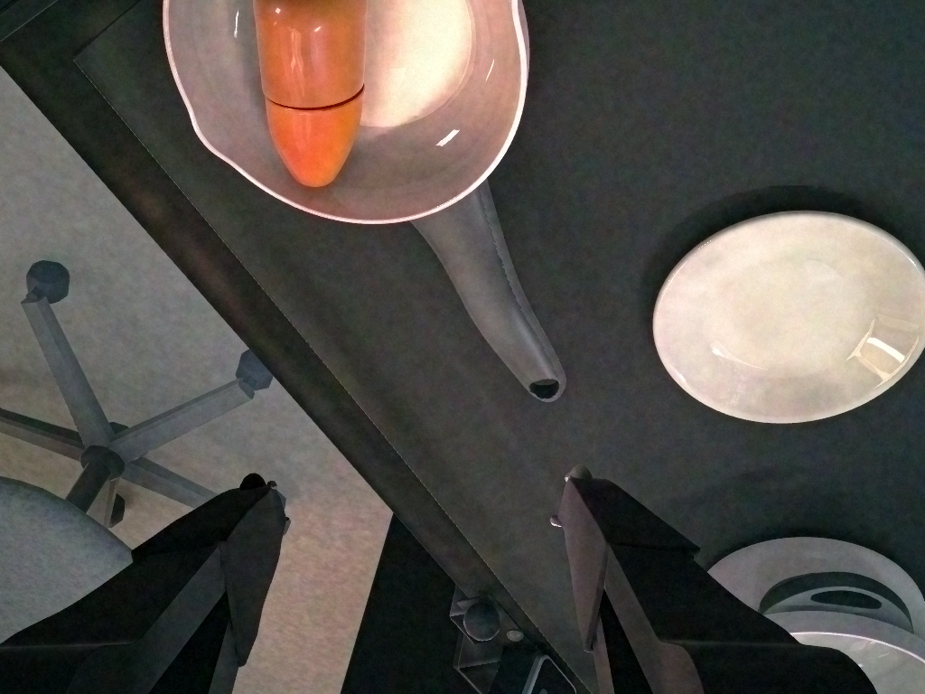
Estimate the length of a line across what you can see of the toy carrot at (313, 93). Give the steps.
Physical size ≈ 3.2 cm
Edge pixels: (263, 93), (364, 93)
Size in pixels = 364 - 263 = 101 px
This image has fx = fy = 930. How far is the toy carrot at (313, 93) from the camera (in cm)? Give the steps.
Depth = focal length · physical size / size in pixels = 930 · 3.2 / 101 = 29.5 cm
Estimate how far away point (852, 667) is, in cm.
10.2
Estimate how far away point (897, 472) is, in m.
0.399
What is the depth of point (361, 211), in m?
0.324
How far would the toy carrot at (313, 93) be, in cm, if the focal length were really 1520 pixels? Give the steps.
Depth = focal length · physical size / size in pixels = 1520 · 3.2 / 101 = 48.2 cm
